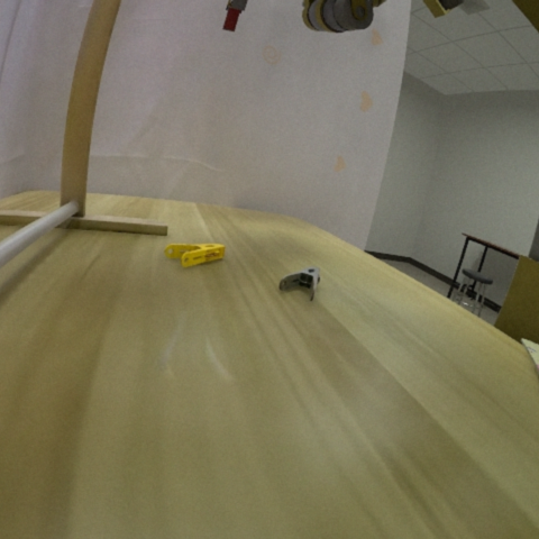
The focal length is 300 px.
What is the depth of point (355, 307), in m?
0.226
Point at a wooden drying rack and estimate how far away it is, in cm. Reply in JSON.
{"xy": [94, 38], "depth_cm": 20.0}
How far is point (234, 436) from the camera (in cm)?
9.1
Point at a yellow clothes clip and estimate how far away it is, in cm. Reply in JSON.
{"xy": [216, 249], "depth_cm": 26.3}
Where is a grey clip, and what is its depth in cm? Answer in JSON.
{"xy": [310, 282], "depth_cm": 24.0}
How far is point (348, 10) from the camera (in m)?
0.385
